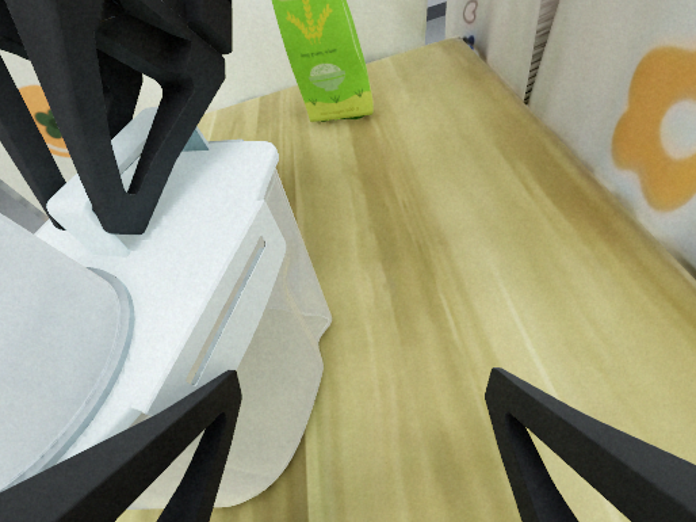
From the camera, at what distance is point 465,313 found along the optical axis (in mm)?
250

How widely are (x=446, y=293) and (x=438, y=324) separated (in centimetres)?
3.0

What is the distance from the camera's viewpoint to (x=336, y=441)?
0.672 feet

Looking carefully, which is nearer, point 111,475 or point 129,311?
point 111,475

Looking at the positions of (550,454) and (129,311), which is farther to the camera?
(550,454)

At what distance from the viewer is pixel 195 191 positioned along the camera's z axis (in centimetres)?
14.3

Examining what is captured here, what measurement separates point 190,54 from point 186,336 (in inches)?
4.01

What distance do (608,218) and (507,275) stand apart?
4.07 inches

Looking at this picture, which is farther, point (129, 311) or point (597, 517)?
point (597, 517)

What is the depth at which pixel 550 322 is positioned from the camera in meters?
0.233

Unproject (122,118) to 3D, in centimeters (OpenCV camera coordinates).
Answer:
(-9.7, -5.9, 14.4)

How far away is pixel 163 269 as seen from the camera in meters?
0.114

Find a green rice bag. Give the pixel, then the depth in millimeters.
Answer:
[316, 14], 382 millimeters

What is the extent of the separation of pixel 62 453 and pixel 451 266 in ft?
0.881

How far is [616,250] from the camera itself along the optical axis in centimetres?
26.1

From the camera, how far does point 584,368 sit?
0.208 metres

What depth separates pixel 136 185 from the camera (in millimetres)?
123

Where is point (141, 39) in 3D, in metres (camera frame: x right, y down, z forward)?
(-0.069, -0.071, 0.115)
